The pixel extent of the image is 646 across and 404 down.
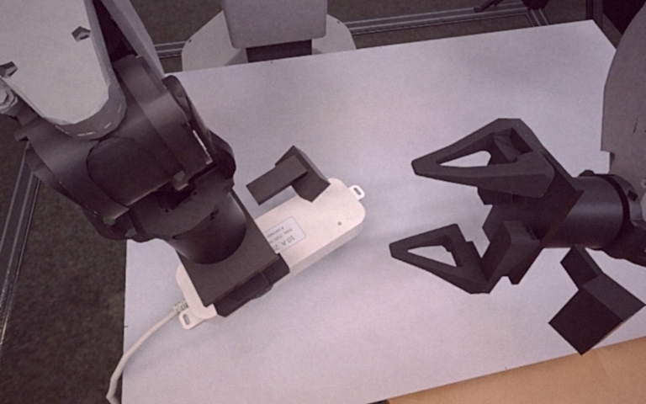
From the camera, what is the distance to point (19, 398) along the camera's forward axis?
35.59 inches

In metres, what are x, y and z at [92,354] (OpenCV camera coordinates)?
(-0.630, 0.417, 0.953)

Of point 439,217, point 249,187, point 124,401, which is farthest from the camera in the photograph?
point 439,217

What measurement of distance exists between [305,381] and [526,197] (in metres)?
0.278

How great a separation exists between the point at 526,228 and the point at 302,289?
0.800ft

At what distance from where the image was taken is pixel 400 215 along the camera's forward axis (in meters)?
0.454

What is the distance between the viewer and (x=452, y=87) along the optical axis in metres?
0.553

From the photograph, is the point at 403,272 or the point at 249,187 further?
the point at 403,272

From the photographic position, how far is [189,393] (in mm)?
360

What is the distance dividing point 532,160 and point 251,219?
0.205m

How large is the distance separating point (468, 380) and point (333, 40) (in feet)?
2.790

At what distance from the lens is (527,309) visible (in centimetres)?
40.7

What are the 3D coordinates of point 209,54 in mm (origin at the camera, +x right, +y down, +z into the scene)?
(-290, -378, 896)

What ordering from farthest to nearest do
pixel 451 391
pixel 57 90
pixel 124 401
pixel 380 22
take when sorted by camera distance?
pixel 380 22
pixel 451 391
pixel 124 401
pixel 57 90

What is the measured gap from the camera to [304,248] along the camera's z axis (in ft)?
1.183

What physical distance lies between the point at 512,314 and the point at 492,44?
451 millimetres

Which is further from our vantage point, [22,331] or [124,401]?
[22,331]

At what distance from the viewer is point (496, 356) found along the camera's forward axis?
383 mm

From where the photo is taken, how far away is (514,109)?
0.537 meters

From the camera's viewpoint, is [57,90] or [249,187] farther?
[249,187]

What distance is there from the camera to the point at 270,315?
1.298ft

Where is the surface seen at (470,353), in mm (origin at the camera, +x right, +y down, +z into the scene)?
(162, 166, 384)

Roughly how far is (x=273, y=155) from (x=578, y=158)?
43.5 centimetres
